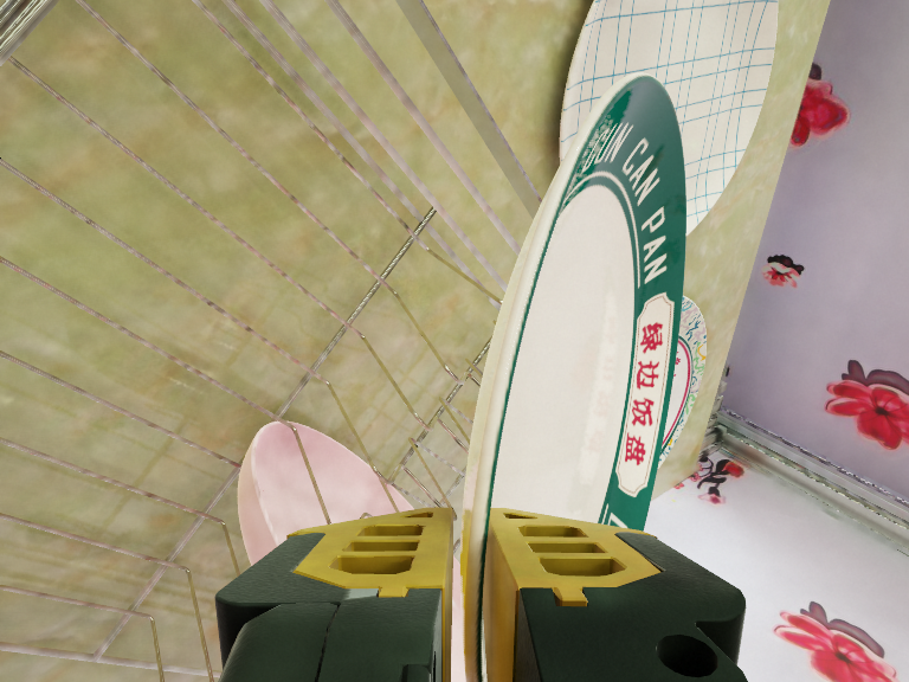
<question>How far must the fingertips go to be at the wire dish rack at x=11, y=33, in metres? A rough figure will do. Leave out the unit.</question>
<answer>0.17</answer>
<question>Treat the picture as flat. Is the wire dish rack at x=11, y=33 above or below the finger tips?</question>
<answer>above</answer>
